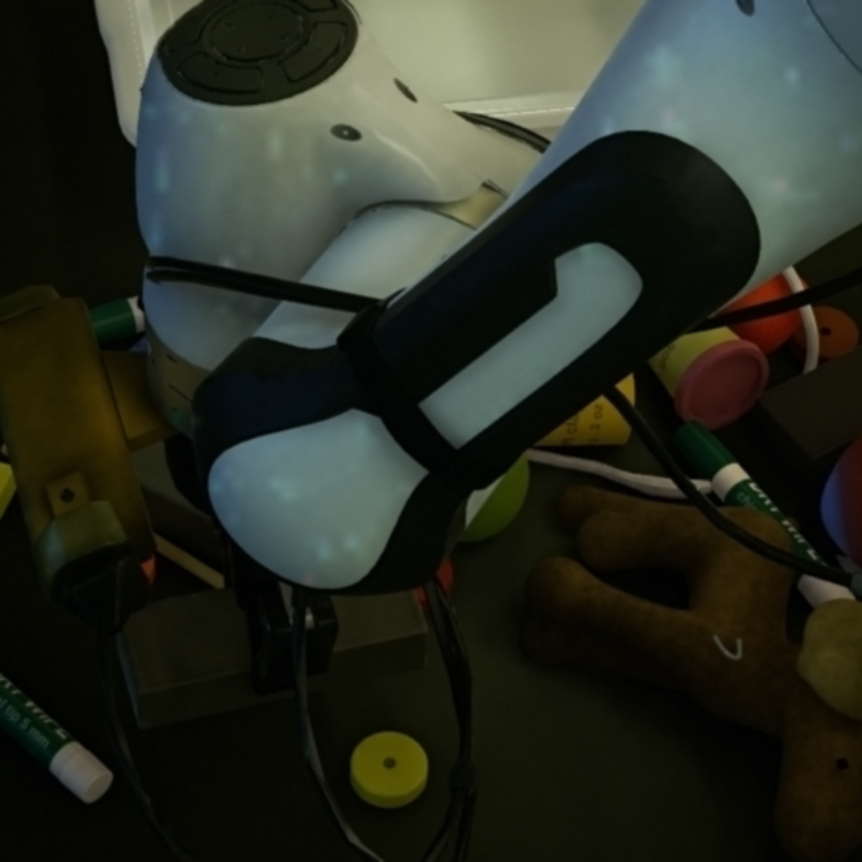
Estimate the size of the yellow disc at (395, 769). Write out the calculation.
Real size ≈ 3.4 cm
Opposite edges: (350, 769), (428, 769)
Size in the image = 428 - 350 = 78 px
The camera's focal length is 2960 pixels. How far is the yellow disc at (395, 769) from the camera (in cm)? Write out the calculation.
Distance = focal length × real size / size in the image = 2960 × 3.4 / 78 = 129.0 cm
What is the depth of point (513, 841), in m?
1.287
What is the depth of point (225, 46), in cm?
100.5
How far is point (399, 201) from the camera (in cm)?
101.0
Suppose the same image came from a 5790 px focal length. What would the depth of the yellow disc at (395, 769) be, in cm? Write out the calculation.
Distance = focal length × real size / size in the image = 5790 × 3.4 / 78 = 252.4 cm
